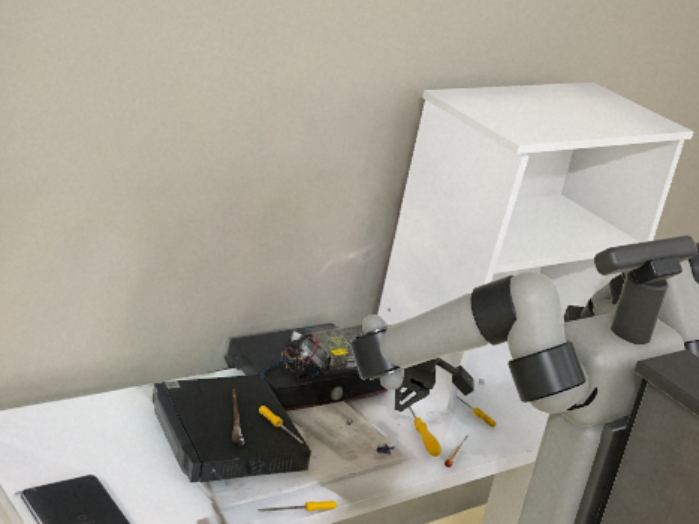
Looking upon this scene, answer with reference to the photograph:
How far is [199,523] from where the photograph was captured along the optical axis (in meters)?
1.970

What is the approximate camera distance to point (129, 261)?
7.262 ft

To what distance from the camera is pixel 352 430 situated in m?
2.281

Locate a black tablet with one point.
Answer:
(68,509)

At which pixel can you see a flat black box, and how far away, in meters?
(171,430), 2.118 meters

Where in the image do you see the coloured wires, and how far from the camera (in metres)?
(295, 354), 2.406 metres

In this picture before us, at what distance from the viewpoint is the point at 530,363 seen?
167.2 cm

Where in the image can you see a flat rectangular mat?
(333, 454)

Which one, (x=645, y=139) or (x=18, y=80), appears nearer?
(x=18, y=80)

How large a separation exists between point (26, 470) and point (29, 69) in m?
0.667

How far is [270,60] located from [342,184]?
35.1 cm

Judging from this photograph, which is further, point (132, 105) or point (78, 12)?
point (132, 105)

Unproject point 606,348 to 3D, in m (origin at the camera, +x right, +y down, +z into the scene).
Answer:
(0.364, 0.122, 1.724)

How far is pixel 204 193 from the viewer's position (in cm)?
224.5

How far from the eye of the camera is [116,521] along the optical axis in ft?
6.288

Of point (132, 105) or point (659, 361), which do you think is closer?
point (659, 361)

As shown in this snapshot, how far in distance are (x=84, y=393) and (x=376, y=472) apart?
58.0 centimetres

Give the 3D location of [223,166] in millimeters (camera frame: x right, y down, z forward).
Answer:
(-235, -178, 2243)

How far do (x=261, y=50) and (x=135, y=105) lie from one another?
260 millimetres

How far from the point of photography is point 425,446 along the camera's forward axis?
7.429 feet

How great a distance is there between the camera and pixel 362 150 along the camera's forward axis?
2.433 meters
